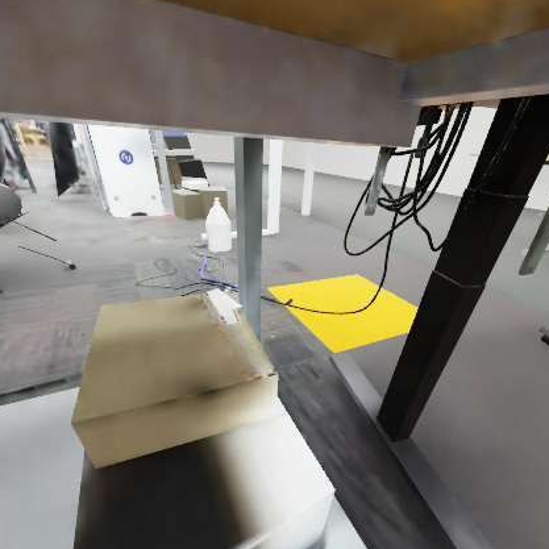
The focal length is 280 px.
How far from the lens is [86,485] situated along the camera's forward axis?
11.66 inches

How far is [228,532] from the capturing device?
9.87 inches

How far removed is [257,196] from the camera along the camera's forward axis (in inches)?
25.49

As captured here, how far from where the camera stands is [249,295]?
2.359 ft

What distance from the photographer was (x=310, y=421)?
2.278 ft

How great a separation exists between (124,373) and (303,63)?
0.38 m

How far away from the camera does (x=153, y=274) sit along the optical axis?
5.294 ft

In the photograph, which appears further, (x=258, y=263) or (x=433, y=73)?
(x=258, y=263)

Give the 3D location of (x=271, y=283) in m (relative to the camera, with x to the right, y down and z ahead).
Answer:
(-0.011, 0.094, 1.568)

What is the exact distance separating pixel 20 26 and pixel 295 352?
95.0cm

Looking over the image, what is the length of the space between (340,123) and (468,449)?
0.82m

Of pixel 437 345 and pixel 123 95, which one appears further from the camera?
pixel 437 345

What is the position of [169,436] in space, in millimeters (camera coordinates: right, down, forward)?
(-143, 225, 339)

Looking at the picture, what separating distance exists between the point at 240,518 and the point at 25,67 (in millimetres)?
398

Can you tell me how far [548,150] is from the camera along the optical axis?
37.3 cm

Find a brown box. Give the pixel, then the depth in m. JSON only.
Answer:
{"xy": [134, 408], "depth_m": 0.307}

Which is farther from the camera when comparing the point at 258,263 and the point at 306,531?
the point at 258,263

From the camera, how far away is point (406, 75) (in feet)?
0.84
